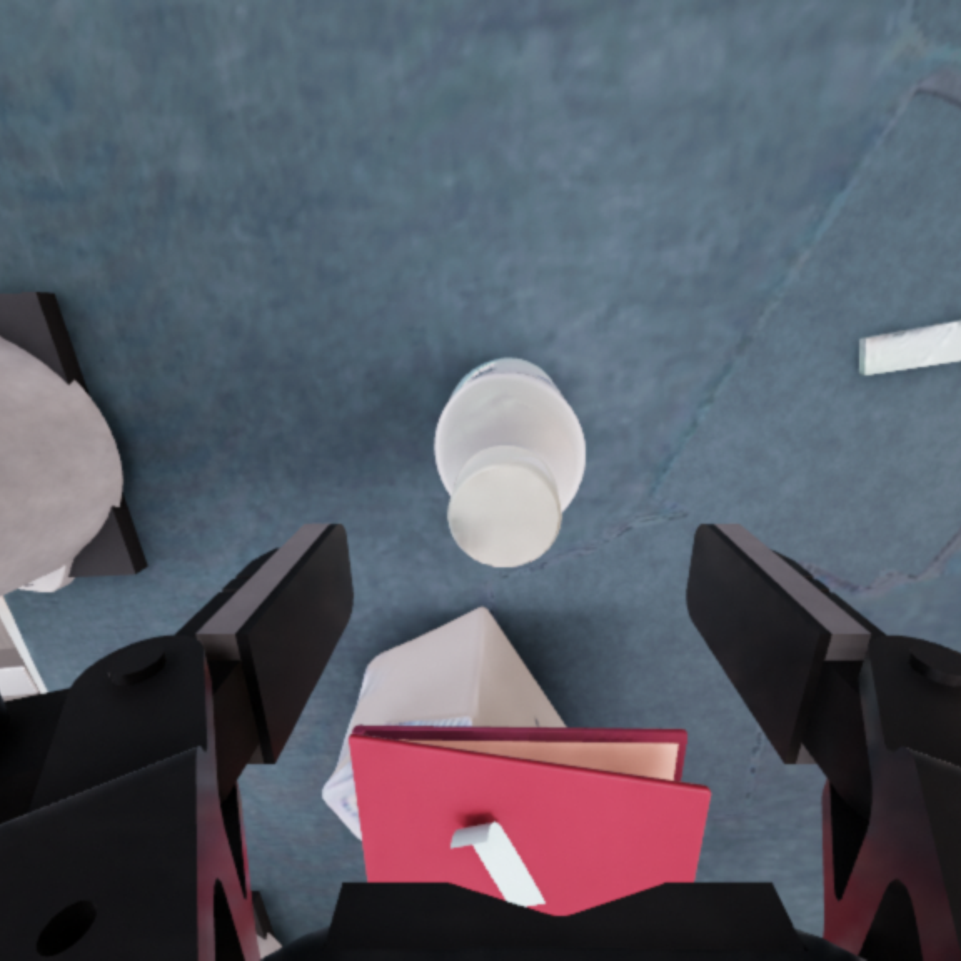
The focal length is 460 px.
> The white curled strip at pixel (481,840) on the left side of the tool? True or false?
true
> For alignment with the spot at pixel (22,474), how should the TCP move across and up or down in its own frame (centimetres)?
24.5 cm left, 2.5 cm down
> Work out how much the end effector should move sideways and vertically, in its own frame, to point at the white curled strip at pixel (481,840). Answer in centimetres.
1.2 cm left, 16.2 cm down
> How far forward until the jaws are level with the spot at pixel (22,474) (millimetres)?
134 mm
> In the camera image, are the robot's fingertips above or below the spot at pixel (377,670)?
above
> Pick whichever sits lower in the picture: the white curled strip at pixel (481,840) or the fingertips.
the white curled strip at pixel (481,840)
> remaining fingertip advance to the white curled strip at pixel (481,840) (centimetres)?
5.0 cm
